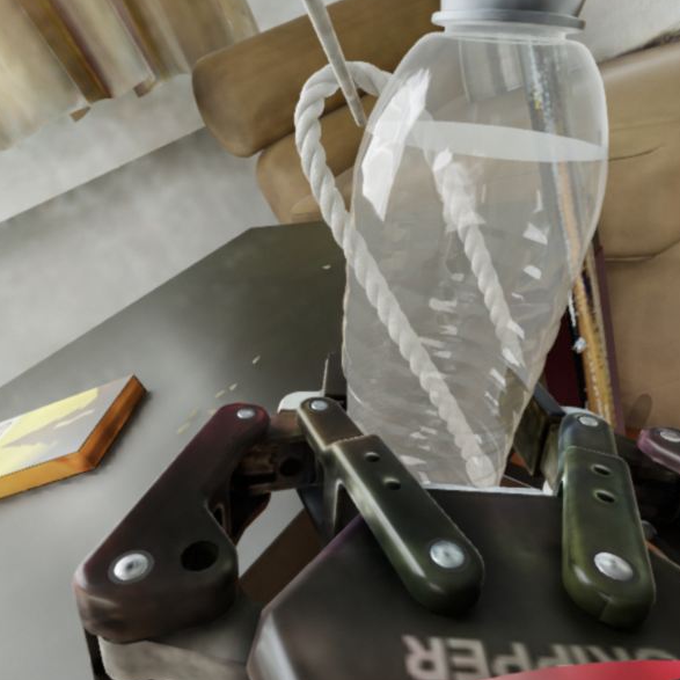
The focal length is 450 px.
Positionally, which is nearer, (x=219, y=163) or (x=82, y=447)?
(x=82, y=447)

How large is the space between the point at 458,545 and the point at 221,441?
0.182ft

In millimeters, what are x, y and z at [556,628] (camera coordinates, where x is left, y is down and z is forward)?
(-32, 43, 67)

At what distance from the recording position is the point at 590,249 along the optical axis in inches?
12.50

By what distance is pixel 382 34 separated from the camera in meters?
0.960

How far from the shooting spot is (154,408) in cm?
36.3

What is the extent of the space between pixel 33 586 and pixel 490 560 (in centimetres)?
27.1

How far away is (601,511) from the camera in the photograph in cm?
8.1

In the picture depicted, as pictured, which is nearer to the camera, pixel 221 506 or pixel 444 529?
pixel 444 529

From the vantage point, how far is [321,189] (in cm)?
21.9

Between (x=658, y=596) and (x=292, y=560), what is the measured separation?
17.0 cm

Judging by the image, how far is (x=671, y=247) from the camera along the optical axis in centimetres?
46.3

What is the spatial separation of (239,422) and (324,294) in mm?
310

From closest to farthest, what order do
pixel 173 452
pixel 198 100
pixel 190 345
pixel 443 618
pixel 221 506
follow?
pixel 443 618
pixel 221 506
pixel 173 452
pixel 190 345
pixel 198 100

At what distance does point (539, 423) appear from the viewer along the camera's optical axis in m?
0.133

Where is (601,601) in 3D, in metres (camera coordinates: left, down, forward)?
(-0.039, 0.039, 0.066)

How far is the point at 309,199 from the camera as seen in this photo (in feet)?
2.800
